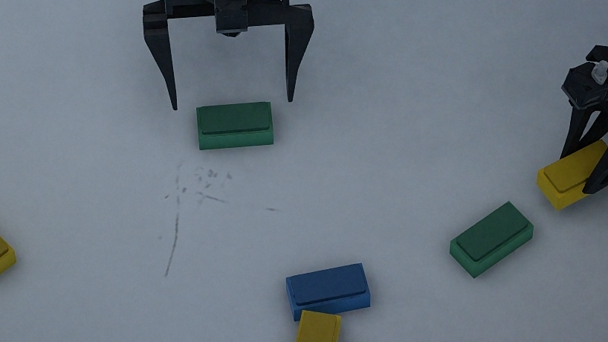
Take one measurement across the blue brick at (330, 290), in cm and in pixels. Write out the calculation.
Real span: about 6.5 cm
Edge pixels: (289, 299), (367, 284)
Span in the image = sqrt((367 - 289)^2 + (299 - 284)^2) = 79 px
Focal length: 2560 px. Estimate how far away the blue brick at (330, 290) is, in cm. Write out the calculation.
Distance = focal length * real span / span in the image = 2560 * 6.5 / 79 = 210.6 cm
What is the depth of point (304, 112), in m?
2.203
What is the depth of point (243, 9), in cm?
202.7
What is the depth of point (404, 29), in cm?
225.0
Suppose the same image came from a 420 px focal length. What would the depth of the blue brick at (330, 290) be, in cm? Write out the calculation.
Distance = focal length * real span / span in the image = 420 * 6.5 / 79 = 34.6 cm
